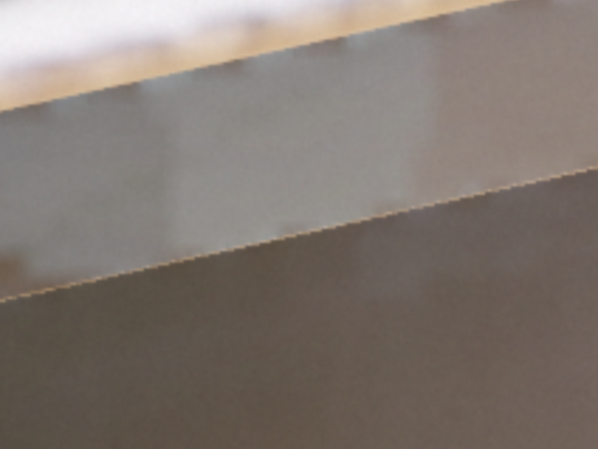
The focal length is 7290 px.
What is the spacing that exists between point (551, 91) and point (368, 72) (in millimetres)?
29

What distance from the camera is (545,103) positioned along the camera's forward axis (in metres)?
0.933

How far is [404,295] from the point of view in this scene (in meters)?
1.385

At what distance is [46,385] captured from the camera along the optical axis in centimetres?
137.8

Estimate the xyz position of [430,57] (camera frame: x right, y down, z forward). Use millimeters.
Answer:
(16, -21, 916)

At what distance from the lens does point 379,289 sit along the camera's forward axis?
1380mm

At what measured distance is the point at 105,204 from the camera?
926 millimetres

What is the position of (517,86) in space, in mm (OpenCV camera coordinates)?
(28, -18, 928)

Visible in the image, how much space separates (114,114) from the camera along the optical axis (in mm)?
907

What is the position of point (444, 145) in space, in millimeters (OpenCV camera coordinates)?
(19, -10, 936)

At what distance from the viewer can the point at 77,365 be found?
1375 mm

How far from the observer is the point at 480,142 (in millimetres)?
938

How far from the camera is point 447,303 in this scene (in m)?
1.392

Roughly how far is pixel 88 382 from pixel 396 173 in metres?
0.448
